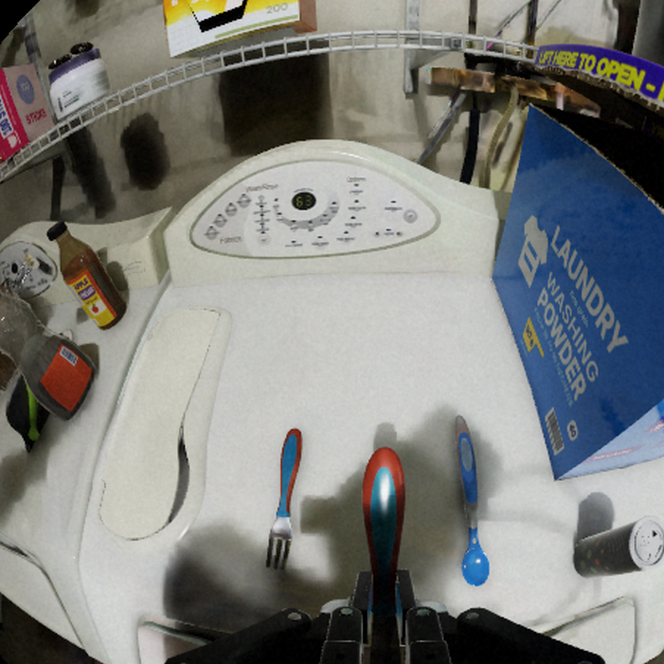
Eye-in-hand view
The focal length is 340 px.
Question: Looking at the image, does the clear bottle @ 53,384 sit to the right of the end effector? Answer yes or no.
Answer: No.

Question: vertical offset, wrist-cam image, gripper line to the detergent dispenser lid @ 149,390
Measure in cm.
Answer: Up 9.7 cm.

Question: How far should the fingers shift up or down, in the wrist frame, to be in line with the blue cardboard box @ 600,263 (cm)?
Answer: Up 18.6 cm.

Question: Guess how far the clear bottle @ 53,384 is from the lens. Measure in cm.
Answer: About 27.0 cm.

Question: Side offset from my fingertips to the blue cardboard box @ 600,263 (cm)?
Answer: Right 15.5 cm.

